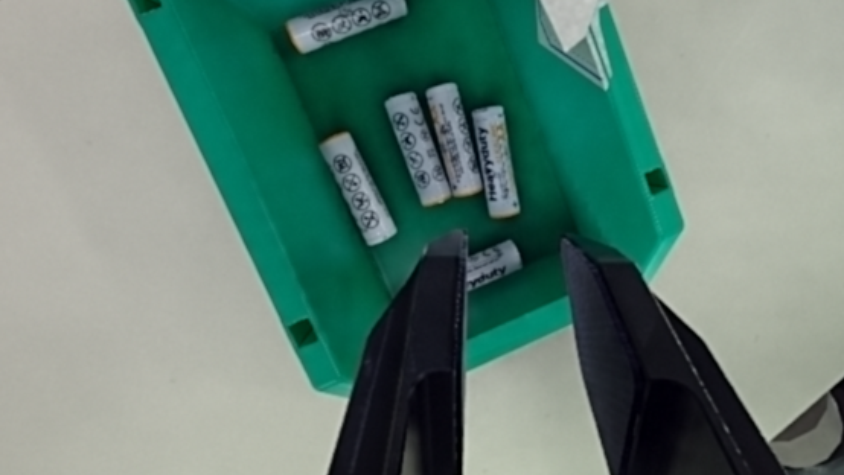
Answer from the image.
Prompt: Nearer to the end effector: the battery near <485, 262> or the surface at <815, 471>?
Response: The battery near <485, 262>

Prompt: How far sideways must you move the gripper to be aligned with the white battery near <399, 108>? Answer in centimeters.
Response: 4.2 cm left

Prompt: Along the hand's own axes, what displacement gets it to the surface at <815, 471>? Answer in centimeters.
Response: 27.6 cm right, then 29.9 cm down, then 12.5 cm forward

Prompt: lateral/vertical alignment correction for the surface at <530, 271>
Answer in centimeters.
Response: 1.6 cm right, then 5.5 cm down

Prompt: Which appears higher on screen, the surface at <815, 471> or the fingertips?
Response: The fingertips

